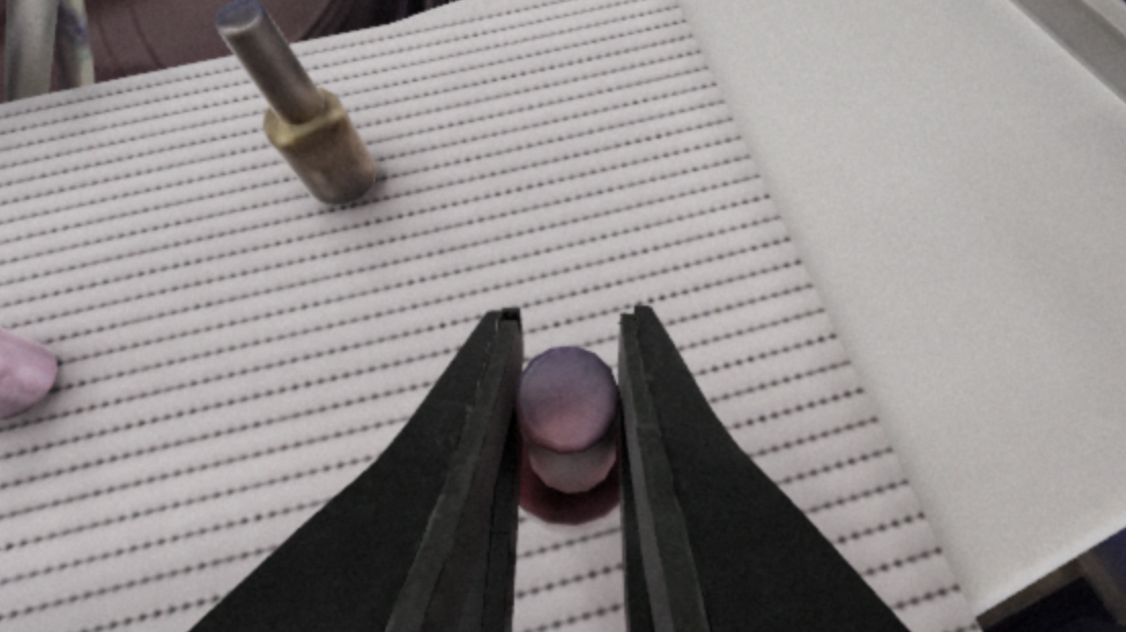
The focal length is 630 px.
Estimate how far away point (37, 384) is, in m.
0.20
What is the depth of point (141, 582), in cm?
18.0
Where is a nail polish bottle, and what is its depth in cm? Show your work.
Pixel: (333, 182)
Edges: (287, 167), (356, 128)
Apparent span = sqrt((356 - 287)^2 + (167 - 128)^2) = 79 px
Physical span: about 2.6 cm
Distance from the camera = focal length * physical span / apparent span = 630 * 2.6 / 79 = 20.7 cm
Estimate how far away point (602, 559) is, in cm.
17.8
